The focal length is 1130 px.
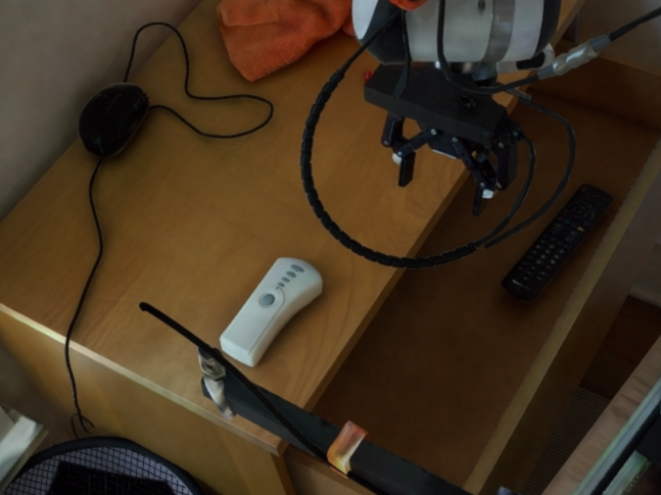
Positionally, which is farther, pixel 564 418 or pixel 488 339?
pixel 564 418

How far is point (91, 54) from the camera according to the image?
1468mm

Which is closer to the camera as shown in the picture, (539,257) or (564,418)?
(539,257)

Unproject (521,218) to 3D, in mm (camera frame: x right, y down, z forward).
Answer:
(266, -40, 1567)

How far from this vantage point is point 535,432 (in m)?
1.299

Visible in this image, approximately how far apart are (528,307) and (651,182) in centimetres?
23.5

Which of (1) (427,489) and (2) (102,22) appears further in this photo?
(2) (102,22)

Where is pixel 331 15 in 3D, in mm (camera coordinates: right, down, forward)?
(1, -303, 1474)

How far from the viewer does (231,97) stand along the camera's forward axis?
57.53 inches

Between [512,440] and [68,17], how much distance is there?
29.34 inches

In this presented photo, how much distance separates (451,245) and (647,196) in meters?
0.295

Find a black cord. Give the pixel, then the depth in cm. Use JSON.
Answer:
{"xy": [71, 373], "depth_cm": 127.4}

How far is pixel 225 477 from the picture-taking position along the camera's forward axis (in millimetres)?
1381

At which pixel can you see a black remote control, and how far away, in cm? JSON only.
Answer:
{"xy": [537, 260], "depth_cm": 148.6}

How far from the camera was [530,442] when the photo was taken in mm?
1295

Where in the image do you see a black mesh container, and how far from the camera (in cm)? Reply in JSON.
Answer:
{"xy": [184, 476], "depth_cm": 145.7}

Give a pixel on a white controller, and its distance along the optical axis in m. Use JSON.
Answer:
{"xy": [283, 280], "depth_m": 1.244}

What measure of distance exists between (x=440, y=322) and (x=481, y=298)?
65 mm

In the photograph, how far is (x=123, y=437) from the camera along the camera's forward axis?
1.511 metres

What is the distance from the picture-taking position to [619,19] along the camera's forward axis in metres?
1.658

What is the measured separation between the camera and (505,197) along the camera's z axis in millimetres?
1592
